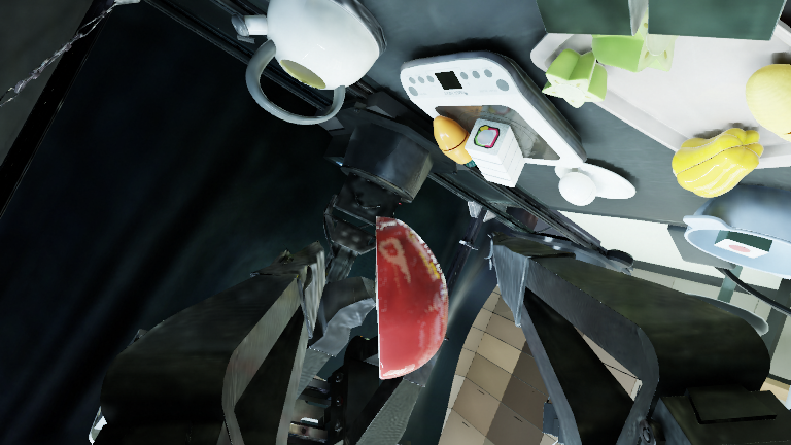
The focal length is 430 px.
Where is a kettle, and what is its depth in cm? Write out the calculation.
Position in the image: (293, 29)
Endpoints: (246, 73), (386, 39)
Apparent span = sqrt((386 - 246)^2 + (73 - 39)^2) = 144 px
Physical span ≈ 14.6 cm
Depth = focal length * physical span / apparent span = 430 * 14.6 / 144 = 43.6 cm
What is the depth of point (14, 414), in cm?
60.8
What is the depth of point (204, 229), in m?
0.715
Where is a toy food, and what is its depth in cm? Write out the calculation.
Position in the image: (403, 269)
Endpoints: (409, 226), (414, 369)
Apparent span = sqrt((414 - 409)^2 + (369 - 226)^2) = 143 px
Physical span ≈ 4.7 cm
Depth = focal length * physical span / apparent span = 430 * 4.7 / 143 = 14.1 cm
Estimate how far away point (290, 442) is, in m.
0.202
